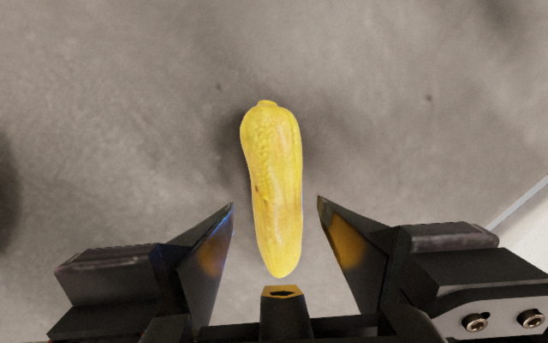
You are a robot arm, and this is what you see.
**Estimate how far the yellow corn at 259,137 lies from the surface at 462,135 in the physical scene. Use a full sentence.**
The surface at 462,135 and the yellow corn at 259,137 sit about 169 millimetres from each other.

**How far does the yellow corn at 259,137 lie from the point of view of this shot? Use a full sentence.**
The picture puts the yellow corn at 259,137 at a depth of 109 millimetres.

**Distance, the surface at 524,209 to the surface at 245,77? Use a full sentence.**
The vector from the surface at 524,209 to the surface at 245,77 has a length of 291 millimetres.

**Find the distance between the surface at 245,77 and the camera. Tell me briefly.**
The depth at the surface at 245,77 is 140 millimetres.

